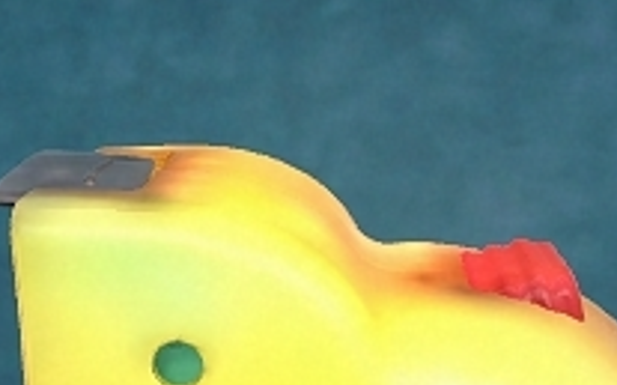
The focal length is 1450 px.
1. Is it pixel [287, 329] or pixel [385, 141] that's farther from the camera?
Pixel [385, 141]
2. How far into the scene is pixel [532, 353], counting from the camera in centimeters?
Around 12.0 centimetres
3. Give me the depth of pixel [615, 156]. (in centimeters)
Around 33.0 centimetres
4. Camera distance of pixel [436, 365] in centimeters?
Around 11.9 centimetres
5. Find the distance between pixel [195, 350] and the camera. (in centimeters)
Around 11.8 centimetres
